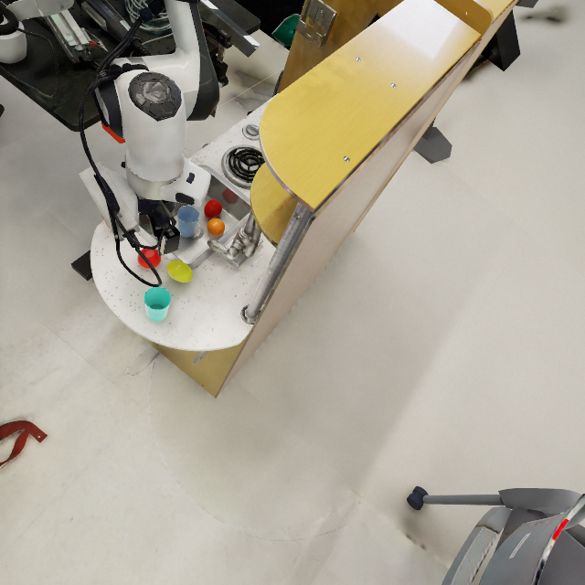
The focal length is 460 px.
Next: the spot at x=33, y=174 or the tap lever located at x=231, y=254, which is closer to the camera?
tap lever located at x=231, y=254
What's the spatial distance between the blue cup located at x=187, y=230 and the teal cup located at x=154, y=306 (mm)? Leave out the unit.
224
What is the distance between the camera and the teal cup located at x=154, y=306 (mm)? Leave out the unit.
914
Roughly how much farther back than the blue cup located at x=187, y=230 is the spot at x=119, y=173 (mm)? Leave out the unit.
646
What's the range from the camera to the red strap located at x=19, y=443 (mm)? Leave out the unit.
1226
